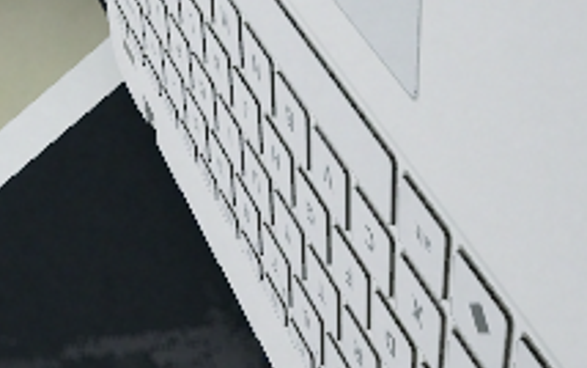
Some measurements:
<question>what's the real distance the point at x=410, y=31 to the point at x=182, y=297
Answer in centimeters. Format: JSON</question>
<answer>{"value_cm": 20.1}</answer>
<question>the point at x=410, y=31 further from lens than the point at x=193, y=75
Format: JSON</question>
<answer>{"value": false}</answer>
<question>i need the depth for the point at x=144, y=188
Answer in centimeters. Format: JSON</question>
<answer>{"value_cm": 39.5}</answer>
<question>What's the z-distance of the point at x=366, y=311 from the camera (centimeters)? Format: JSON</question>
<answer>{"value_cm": 23.2}</answer>
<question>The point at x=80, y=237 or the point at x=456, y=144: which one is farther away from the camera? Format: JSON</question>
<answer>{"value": "point at x=80, y=237"}</answer>
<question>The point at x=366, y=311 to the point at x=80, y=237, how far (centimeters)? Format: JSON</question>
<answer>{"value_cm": 18.3}</answer>
